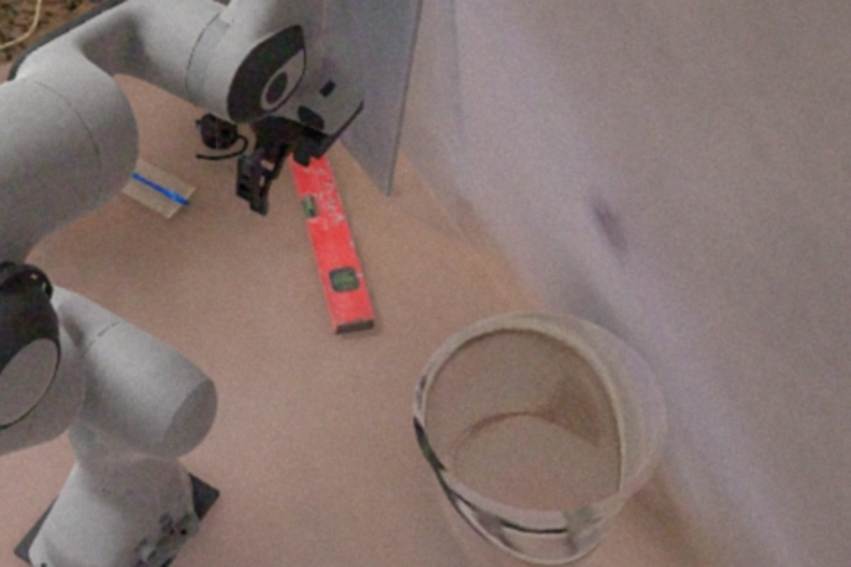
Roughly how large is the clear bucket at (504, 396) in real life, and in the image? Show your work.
Physical size ≈ 31.1 cm
Edge pixels: (456, 528), (605, 329)
Size in pixels = √((605 - 456)² + (528 - 329)²) = 249 px
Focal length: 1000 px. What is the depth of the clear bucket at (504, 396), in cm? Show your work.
Distance = focal length · physical size / size in pixels = 1000 · 31.1 / 249 = 124.9 cm
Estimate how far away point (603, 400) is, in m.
1.30
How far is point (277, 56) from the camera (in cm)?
90.7
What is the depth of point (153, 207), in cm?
154.7
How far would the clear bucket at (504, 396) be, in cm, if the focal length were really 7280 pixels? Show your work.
Distance = focal length · physical size / size in pixels = 7280 · 31.1 / 249 = 909.3 cm
